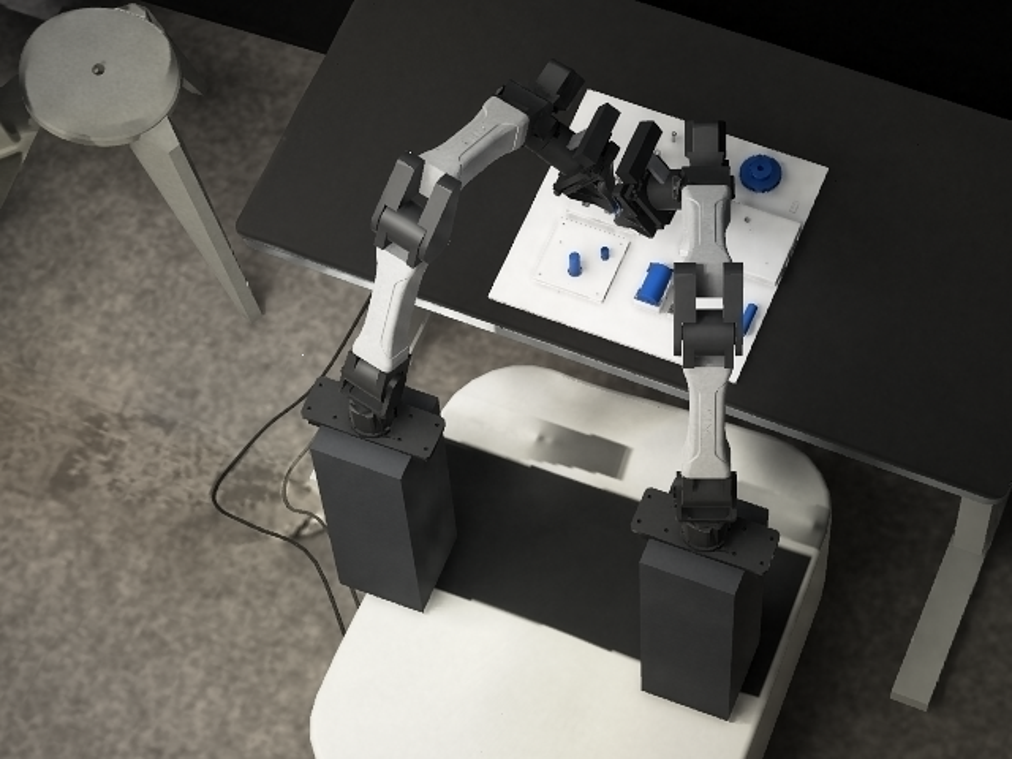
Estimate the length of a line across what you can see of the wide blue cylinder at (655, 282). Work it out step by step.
Actual span ≈ 6.0 cm
Edge pixels: (646, 301), (664, 265)
Apparent span = √((664 − 646)² + (301 − 265)²) = 40 px
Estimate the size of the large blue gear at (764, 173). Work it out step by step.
Actual span ≈ 6.0 cm
Edge pixels: (740, 173), (780, 173)
Apparent span = 780 − 740 = 40 px
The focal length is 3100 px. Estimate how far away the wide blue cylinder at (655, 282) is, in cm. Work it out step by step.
Depth = focal length × actual span / apparent span = 3100 × 6.0 / 40 = 465.0 cm
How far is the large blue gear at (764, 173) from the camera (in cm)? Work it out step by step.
Depth = focal length × actual span / apparent span = 3100 × 6.0 / 40 = 465.0 cm
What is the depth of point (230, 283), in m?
5.295
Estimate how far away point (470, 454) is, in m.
4.898
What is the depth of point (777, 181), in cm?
454.5
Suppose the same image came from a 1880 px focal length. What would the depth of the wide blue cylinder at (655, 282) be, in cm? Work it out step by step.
Depth = focal length × actual span / apparent span = 1880 × 6.0 / 40 = 282.0 cm
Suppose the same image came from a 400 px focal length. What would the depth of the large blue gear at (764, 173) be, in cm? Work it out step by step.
Depth = focal length × actual span / apparent span = 400 × 6.0 / 40 = 60.0 cm
